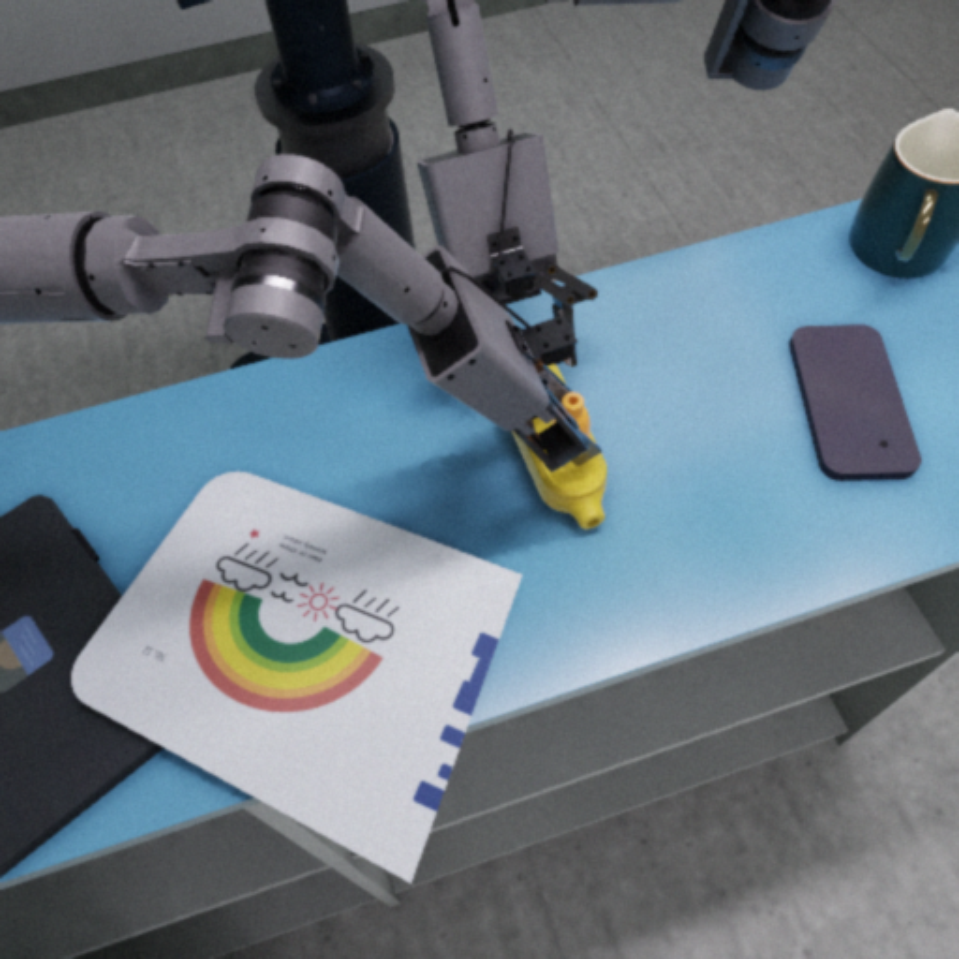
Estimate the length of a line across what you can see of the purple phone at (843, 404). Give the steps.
True span ≈ 8.7 cm
Edges: (805, 414), (898, 391)
Span in the image = √((898 − 805)² + (414 − 391)²) = 96 px
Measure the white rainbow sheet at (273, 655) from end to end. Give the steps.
True span ≈ 29.3 cm
Edges: (121, 599), (466, 728)
Span in the image = √((466 − 121)² + (728 − 599)²) = 368 px
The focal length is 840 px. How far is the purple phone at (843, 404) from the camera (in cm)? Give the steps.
Distance from the camera = focal length × true span / span in the image = 840 × 8.7 / 96 = 76.1 cm
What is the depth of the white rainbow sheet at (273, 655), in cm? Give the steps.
Distance from the camera = focal length × true span / span in the image = 840 × 29.3 / 368 = 66.9 cm
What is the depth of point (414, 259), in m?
0.489
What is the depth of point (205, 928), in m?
1.264
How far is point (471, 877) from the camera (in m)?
1.346
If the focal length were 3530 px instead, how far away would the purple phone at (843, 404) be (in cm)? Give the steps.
Distance from the camera = focal length × true span / span in the image = 3530 × 8.7 / 96 = 319.9 cm
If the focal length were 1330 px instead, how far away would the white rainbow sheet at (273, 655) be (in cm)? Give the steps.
Distance from the camera = focal length × true span / span in the image = 1330 × 29.3 / 368 = 105.9 cm
